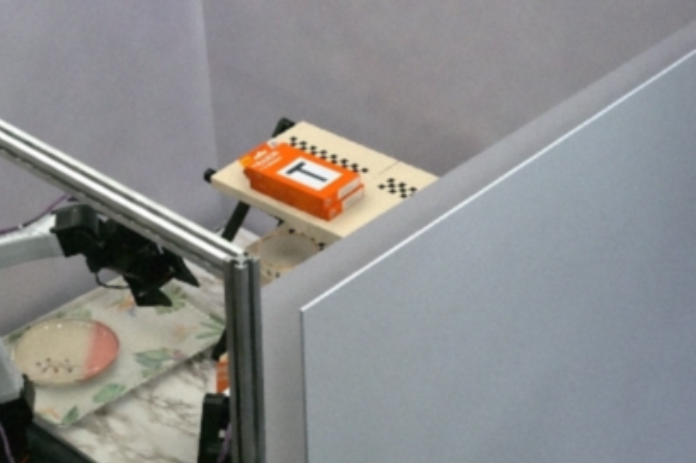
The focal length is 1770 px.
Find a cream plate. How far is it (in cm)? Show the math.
Position in the image: (84, 353)
Edge pixels: (11, 351), (119, 351)
Size in pixels = 119 - 11 = 108 px
Physical size ≈ 21.0 cm
Depth = focal length · physical size / size in pixels = 1770 · 21.0 / 108 = 344.2 cm
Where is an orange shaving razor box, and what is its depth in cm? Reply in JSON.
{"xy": [324, 182], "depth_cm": 303.2}
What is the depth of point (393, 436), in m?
2.27
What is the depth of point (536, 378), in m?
2.49
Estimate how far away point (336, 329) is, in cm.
207.0
